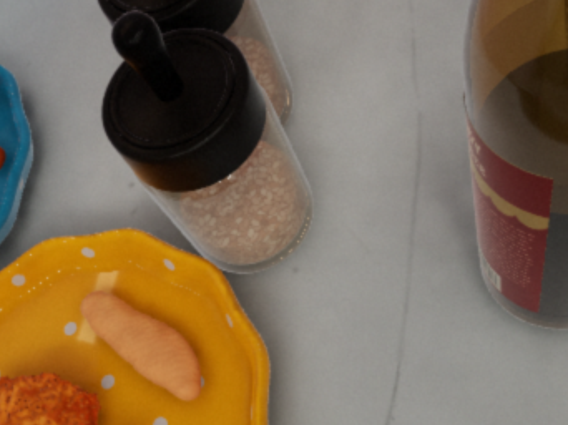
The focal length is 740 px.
Input: what is distance of the soy sauce bottle at (553, 110) to the camera
Use meters. Return JSON.
Output: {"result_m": 0.184}
Input: what depth is the pale orange sausage at (128, 332) at
Use meters. Return JSON.
Output: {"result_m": 0.343}
Input: If I'm looking through this camera, how far away is the jar at (256, 229), in meters? Return JSON.
Output: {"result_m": 0.327}
Input: Checking: how far is the spot at pixel (452, 304) from my camera right now, in meters? Return JSON.
Output: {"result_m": 0.331}
Input: distance from camera to the spot at pixel (148, 131), in meters? Return JSON.
Output: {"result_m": 0.281}
Input: Check which of the spot at pixel (406, 263) and the spot at pixel (117, 57) is farther from the camera. Return JSON.
Output: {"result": "spot at pixel (117, 57)"}
